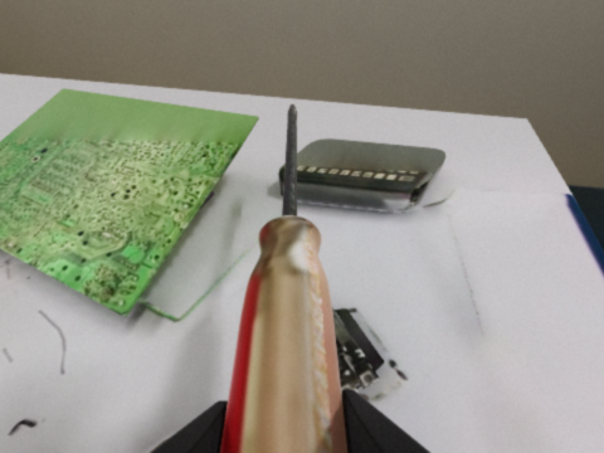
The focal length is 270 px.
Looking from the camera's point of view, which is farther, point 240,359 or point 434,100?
point 434,100

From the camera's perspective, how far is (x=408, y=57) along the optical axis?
3.087 feet

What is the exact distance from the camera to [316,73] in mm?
1046

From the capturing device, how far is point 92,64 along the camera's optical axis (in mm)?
1238

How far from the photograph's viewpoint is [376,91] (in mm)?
1043

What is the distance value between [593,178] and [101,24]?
2119 millimetres

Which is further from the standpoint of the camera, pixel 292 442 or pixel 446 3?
pixel 446 3

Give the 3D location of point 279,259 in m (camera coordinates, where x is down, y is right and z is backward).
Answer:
(0.009, -0.006, -0.075)

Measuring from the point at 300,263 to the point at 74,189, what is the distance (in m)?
0.234

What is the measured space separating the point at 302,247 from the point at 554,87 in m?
1.278

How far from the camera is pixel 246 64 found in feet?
3.548

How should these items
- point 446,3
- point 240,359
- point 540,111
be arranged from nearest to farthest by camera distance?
point 240,359
point 446,3
point 540,111

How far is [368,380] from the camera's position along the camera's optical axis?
0.481 ft

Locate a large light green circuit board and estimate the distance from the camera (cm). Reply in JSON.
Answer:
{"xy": [73, 210], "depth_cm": 20.2}

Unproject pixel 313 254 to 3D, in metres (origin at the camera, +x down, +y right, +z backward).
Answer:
(0.009, 0.004, -0.082)

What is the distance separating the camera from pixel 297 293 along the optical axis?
67 millimetres

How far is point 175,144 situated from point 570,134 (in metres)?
1.370

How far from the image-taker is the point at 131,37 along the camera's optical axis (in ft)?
3.626
